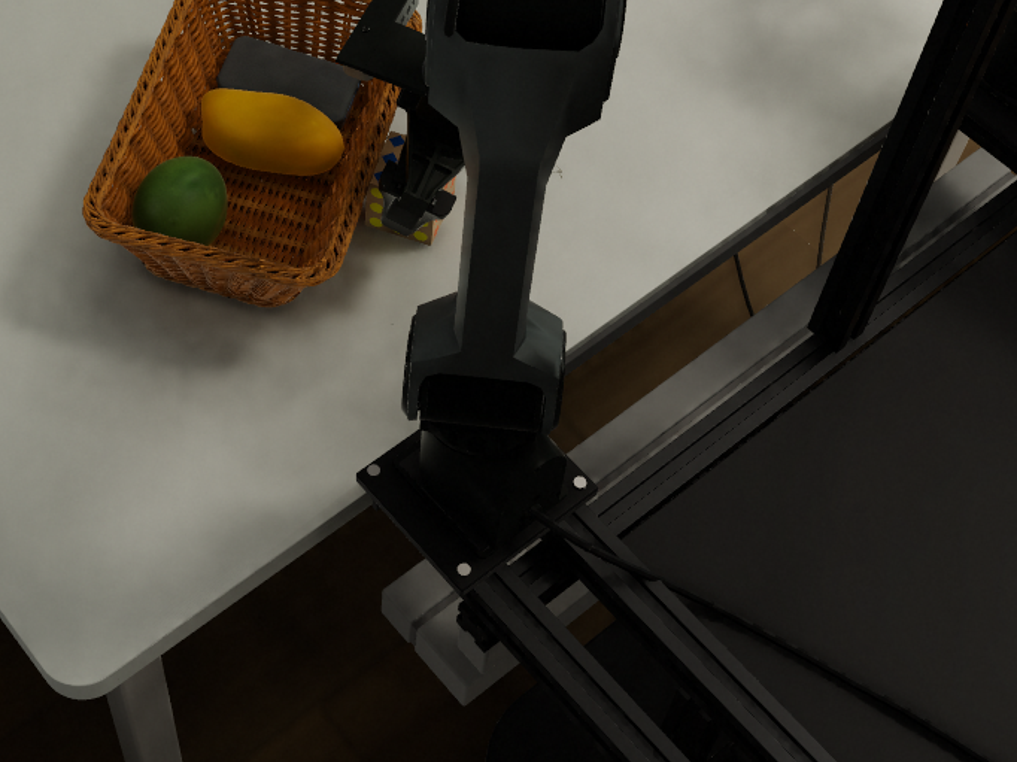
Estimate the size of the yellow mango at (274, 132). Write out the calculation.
True span ~ 11.0 cm
Endpoints: (202, 122), (342, 142)
Span in the image = sqrt((342 - 202)**2 + (142 - 122)**2) = 141 px
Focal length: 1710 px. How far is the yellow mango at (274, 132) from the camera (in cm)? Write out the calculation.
Distance from the camera = focal length * true span / span in the image = 1710 * 11.0 / 141 = 133.4 cm
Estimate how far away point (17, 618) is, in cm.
114.3
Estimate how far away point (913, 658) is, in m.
1.131
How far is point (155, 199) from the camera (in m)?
1.248
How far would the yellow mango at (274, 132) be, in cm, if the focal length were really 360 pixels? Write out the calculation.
Distance from the camera = focal length * true span / span in the image = 360 * 11.0 / 141 = 28.1 cm
